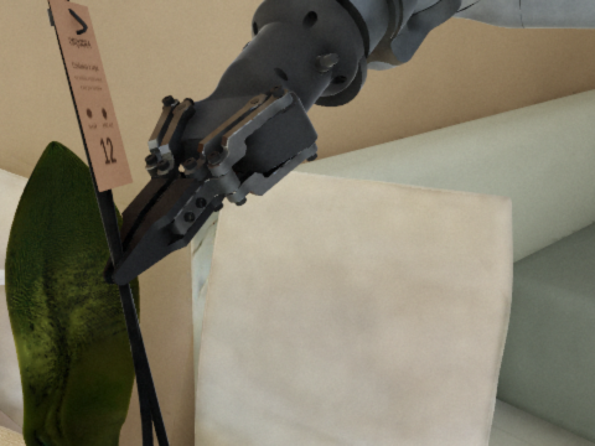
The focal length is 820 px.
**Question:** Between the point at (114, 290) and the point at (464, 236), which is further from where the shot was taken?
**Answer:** point at (464, 236)

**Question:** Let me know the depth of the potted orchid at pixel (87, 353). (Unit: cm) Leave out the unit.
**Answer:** 42.9

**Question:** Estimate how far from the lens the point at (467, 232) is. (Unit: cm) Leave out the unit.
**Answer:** 114.8

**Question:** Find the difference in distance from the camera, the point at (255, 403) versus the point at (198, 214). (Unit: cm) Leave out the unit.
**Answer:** 83.7

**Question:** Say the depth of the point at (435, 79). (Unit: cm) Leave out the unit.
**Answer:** 224.3

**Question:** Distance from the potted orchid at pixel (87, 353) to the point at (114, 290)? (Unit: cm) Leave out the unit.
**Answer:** 3.6

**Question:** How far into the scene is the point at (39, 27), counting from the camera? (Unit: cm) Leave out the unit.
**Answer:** 139.8

